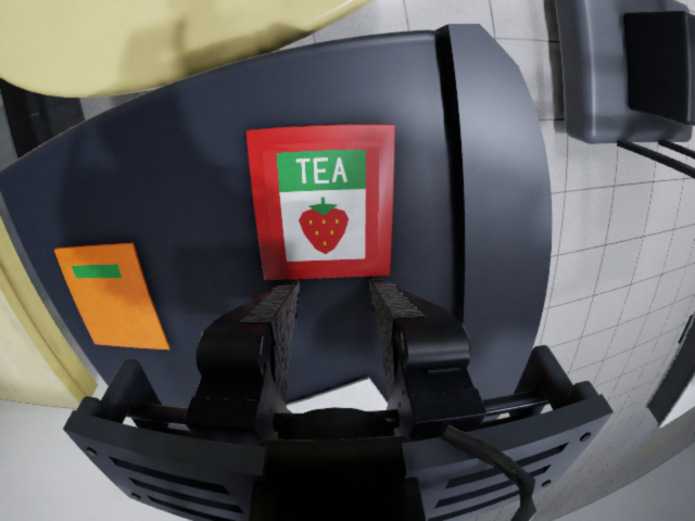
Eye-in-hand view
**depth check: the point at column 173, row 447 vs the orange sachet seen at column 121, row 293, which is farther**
The orange sachet seen at column 121, row 293

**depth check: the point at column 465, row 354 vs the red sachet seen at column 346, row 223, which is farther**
The red sachet seen at column 346, row 223

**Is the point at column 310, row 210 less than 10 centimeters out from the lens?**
No

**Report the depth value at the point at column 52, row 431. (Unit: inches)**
22.1 inches

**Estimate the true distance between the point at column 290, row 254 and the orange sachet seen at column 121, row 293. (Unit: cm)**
10.7 centimeters

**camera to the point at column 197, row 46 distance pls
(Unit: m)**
0.317 meters

